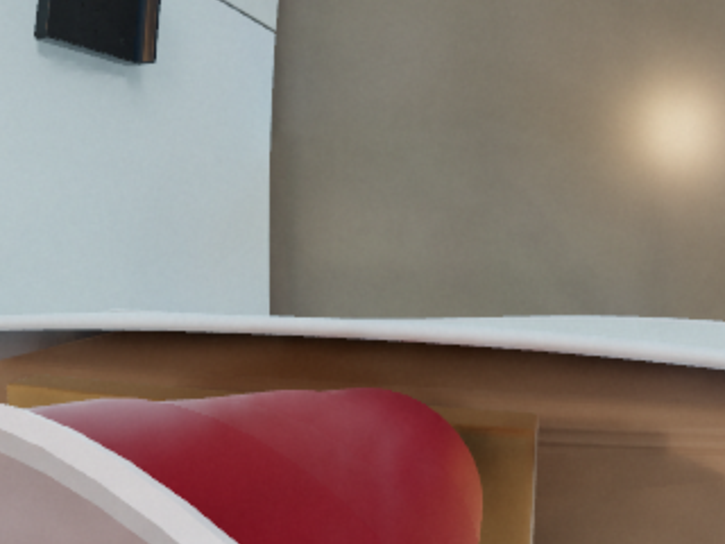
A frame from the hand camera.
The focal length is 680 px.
depth of the spot at pixel (x=599, y=48): 615mm.
viewer distance to the spot at pixel (x=465, y=166): 660mm.
shallower of the spot at pixel (x=291, y=345) and the spot at pixel (x=331, y=23): The spot at pixel (x=291, y=345).
true distance the spot at pixel (x=619, y=397) to the spot at pixel (x=599, y=48): 516mm.
the spot at pixel (x=173, y=21) to the spot at pixel (x=465, y=166) straight line: 311mm.
camera-to-spot at pixel (x=619, y=397) distance: 193mm.
the spot at pixel (x=173, y=21) depth: 498mm.
